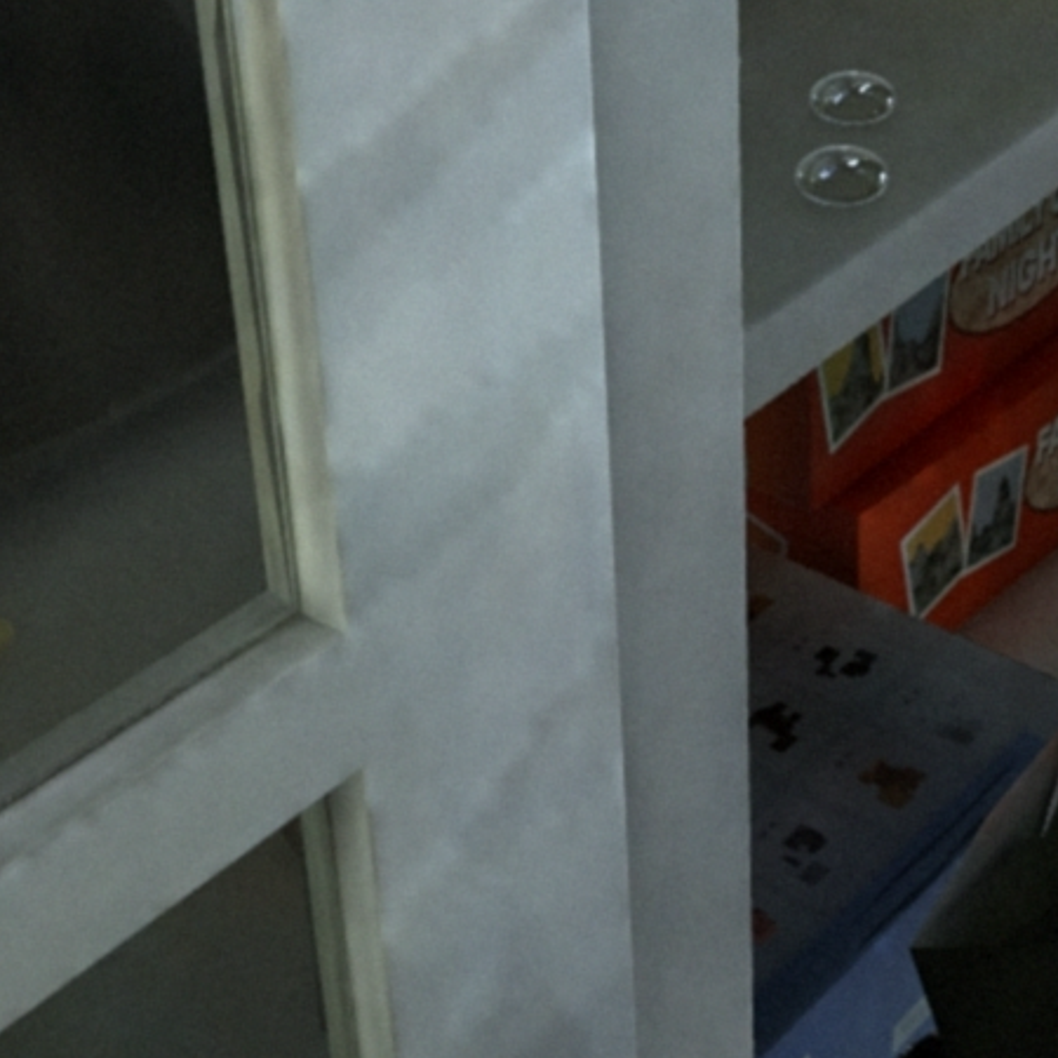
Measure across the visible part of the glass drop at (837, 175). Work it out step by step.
Actual size ~ 2.0 cm
Edge pixels: (794, 175), (888, 175)
Size in the image = 888 - 794 = 94 px
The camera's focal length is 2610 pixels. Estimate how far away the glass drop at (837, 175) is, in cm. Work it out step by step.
Depth = focal length * actual size / size in the image = 2610 * 2.0 / 94 = 55.5 cm
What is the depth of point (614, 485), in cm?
43.6
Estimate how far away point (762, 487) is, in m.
0.818
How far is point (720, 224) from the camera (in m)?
0.438
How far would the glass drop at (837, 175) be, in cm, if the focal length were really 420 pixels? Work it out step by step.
Depth = focal length * actual size / size in the image = 420 * 2.0 / 94 = 8.9 cm
